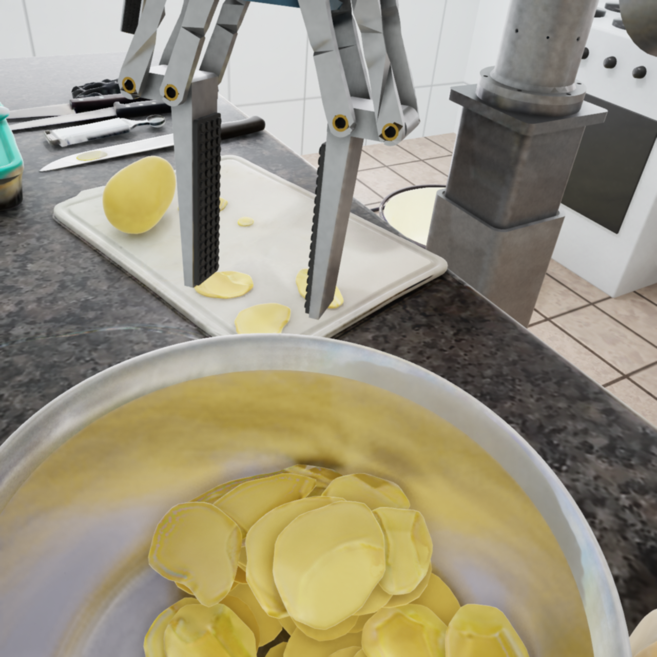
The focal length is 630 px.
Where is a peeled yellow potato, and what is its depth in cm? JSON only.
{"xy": [148, 197], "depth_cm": 63.2}
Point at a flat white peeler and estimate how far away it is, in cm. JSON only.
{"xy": [118, 127], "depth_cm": 88.0}
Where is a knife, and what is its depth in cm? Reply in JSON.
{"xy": [134, 108], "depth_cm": 94.9}
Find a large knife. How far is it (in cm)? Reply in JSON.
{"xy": [147, 143], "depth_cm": 86.3}
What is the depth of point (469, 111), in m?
0.825
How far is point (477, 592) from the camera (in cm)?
34.8
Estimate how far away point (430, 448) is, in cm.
34.4
